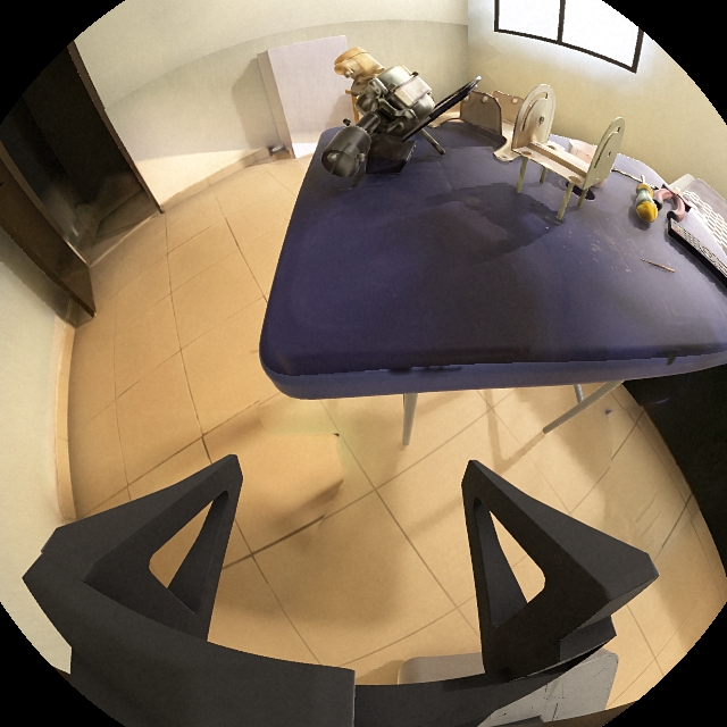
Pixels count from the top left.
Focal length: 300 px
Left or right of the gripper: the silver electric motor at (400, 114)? right
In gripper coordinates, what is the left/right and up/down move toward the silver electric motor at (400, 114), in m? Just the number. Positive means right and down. (+0.037, -0.213)
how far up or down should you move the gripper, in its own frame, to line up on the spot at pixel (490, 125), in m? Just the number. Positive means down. -0.257
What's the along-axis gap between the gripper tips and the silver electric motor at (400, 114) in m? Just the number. 0.217
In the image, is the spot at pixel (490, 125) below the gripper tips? no
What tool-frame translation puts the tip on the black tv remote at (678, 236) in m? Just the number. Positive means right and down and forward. (+0.381, -0.143, +0.162)
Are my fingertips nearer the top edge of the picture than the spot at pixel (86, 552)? yes
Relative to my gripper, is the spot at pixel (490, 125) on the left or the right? right
